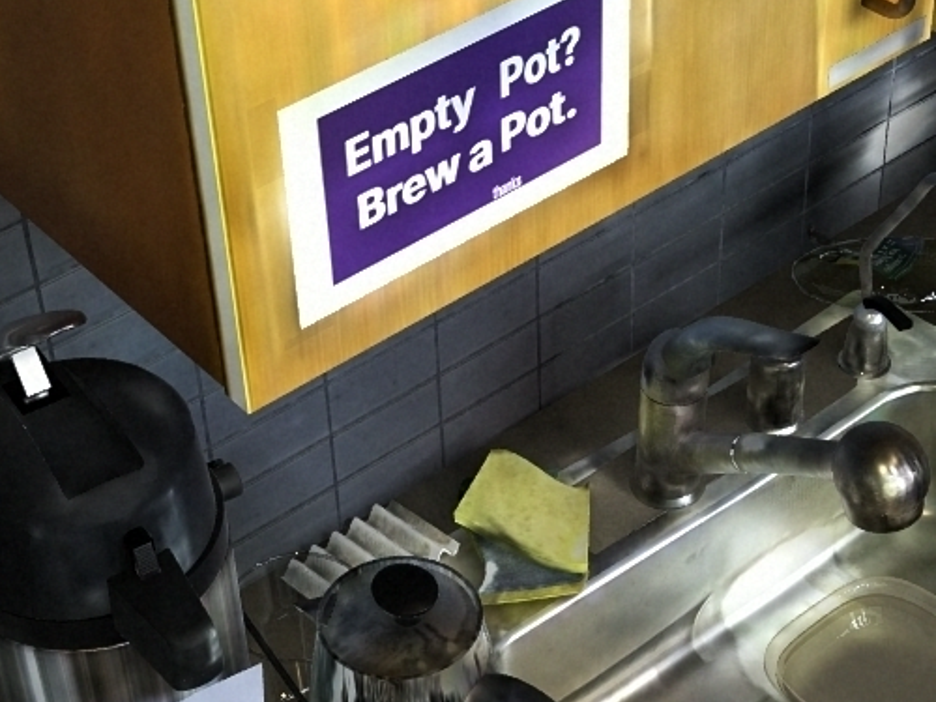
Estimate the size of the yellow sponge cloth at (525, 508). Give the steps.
Physical size ≈ 9.1 cm
Edges: (470, 487), (587, 532)
Apparent size = sqrt((587 - 470)^2 + (532 - 487)^2) = 125 px
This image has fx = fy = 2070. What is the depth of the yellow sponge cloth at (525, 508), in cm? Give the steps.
Distance from the camera = focal length * physical size / apparent size = 2070 * 9.1 / 125 = 150.7 cm
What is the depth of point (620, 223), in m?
1.559
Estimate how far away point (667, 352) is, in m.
1.434
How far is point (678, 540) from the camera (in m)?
1.499
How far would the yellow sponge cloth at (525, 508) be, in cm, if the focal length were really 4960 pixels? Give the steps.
Distance from the camera = focal length * physical size / apparent size = 4960 * 9.1 / 125 = 361.1 cm
